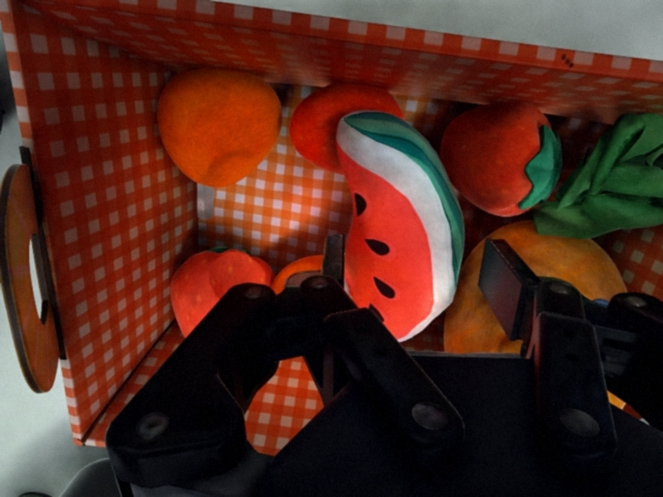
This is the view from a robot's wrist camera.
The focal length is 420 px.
So how far away from us is the small orange fruit toy at pixel (217, 113) in this picture?
a. 2.1 cm b. 8.3 cm c. 16.5 cm d. 4.1 cm
c
So how far away from us is the watermelon slice plush at pixel (404, 261) in this picture?
a. 33.2 cm b. 9.6 cm c. 17.9 cm
c
So how far away from us is the point at (234, 104) in this picture?
a. 8.1 cm b. 34.1 cm c. 16.7 cm
c
So how far away from us is the point at (182, 311) in this picture?
a. 9.5 cm b. 4.4 cm c. 20.6 cm
c
So how far away from us is the strawberry plush at pixel (489, 149) in this picture?
a. 16.8 cm b. 26.1 cm
a
